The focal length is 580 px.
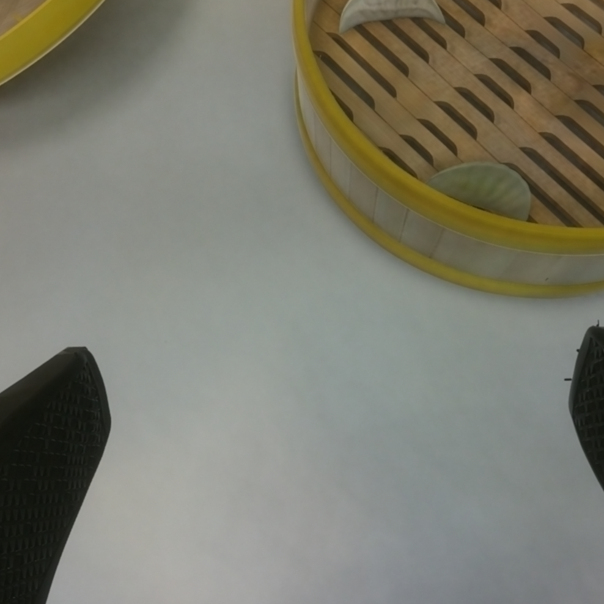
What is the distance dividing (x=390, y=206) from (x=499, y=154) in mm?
75

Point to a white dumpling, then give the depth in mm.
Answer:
(374,5), 319 mm

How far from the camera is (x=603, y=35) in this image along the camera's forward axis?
1.053ft

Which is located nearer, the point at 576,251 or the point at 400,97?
the point at 576,251

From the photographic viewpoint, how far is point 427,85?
0.317 meters

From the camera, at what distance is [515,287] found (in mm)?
293

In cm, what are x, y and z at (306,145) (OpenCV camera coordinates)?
(0.3, -8.8, 32.8)

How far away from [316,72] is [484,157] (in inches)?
3.94

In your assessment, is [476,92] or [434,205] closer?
[434,205]

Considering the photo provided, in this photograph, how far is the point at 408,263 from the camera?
31.2cm

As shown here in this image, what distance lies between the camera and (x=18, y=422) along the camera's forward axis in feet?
0.298

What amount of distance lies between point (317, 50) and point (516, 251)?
0.537 feet

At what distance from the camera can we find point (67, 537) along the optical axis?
0.106 m

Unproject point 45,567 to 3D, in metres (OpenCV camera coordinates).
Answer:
(-0.044, 0.045, 0.099)

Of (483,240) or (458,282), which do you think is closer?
(483,240)

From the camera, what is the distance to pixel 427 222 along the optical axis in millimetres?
265

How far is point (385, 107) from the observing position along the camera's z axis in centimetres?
31.4

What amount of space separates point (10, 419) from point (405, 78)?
288mm

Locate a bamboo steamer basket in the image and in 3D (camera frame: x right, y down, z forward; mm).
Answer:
(362,189), at (30, -55, 283)

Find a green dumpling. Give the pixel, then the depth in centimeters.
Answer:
[505,185], 28.1 centimeters
